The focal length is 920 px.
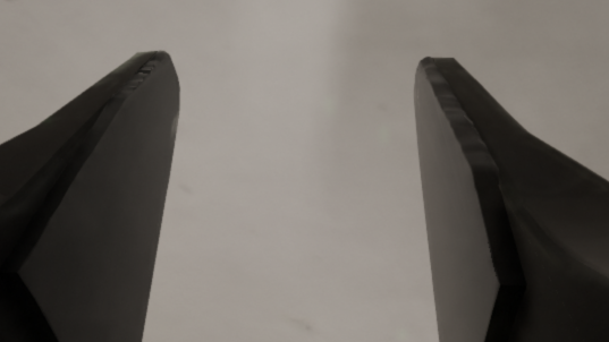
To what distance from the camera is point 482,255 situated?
0.093 meters

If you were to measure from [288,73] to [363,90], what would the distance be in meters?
0.024

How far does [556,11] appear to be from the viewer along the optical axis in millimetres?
264

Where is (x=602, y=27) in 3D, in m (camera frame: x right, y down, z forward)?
(0.085, -0.041, 0.265)

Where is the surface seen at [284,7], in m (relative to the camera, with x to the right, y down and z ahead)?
(-0.006, -0.049, 0.274)

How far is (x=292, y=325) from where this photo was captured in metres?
0.379

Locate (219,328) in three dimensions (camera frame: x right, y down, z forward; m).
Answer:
(-0.036, 0.066, 0.387)

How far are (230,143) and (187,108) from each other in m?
0.020

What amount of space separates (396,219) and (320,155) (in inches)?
1.52

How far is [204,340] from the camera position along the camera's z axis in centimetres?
39.4

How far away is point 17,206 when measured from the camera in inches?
3.53

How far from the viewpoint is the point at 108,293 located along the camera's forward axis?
4.60 inches

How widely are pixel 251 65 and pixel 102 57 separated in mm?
49

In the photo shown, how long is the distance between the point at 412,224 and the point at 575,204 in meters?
0.243

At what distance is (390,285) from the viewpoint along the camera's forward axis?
0.354 meters

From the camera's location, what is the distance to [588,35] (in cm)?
26.8

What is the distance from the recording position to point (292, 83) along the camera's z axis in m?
0.294
